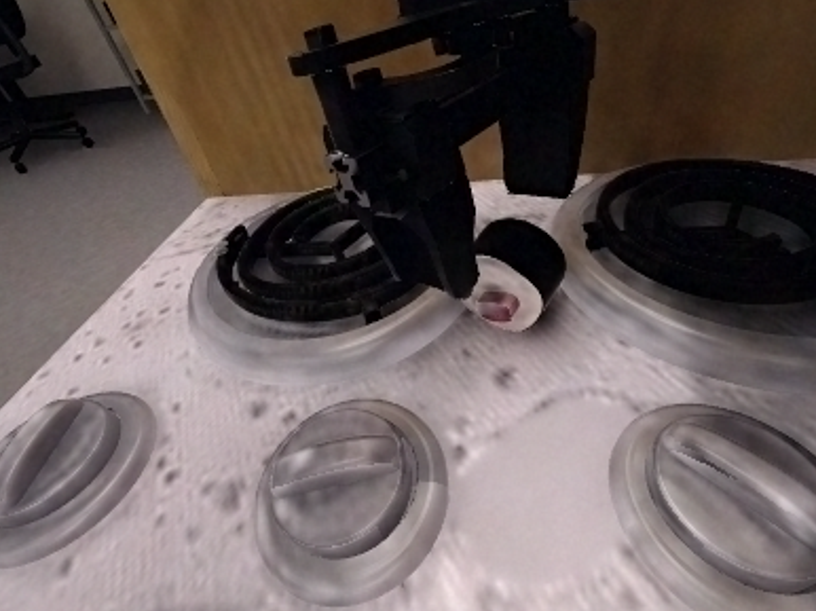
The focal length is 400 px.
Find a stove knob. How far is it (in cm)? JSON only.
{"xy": [335, 470], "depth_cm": 9.9}
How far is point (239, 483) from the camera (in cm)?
11.8
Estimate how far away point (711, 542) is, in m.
0.08
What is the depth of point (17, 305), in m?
1.28
